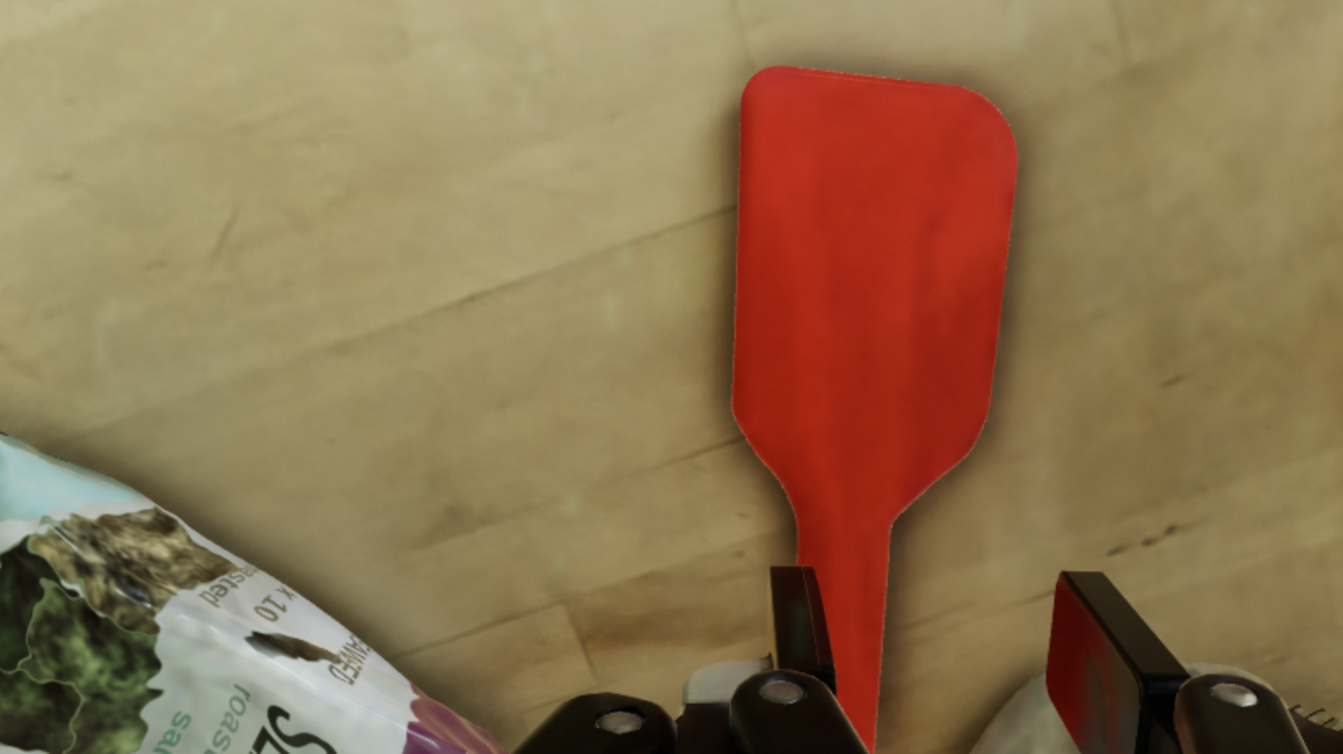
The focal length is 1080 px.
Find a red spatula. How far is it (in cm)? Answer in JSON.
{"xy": [888, 185], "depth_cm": 21.2}
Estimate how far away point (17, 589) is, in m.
0.191
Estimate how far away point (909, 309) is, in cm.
22.0
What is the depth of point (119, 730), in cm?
19.7
